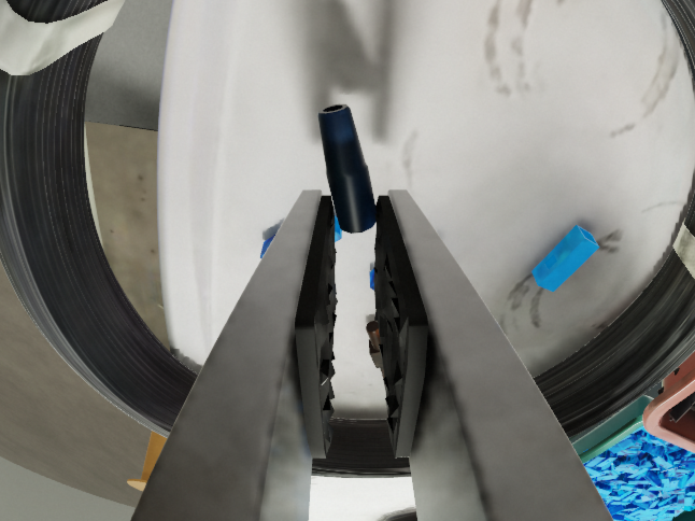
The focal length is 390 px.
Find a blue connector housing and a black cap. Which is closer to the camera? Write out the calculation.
Blue connector housing: pixel (566, 249), depth ≈ 12.6 cm
Black cap: pixel (335, 144), depth ≈ 6.5 cm
Comparison: 6.5 < 12.6
Closer to the camera: black cap
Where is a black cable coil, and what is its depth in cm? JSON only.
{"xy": [40, 102], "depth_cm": 5.8}
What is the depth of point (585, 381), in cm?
16.9
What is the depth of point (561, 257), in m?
0.127
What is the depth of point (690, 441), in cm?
18.9
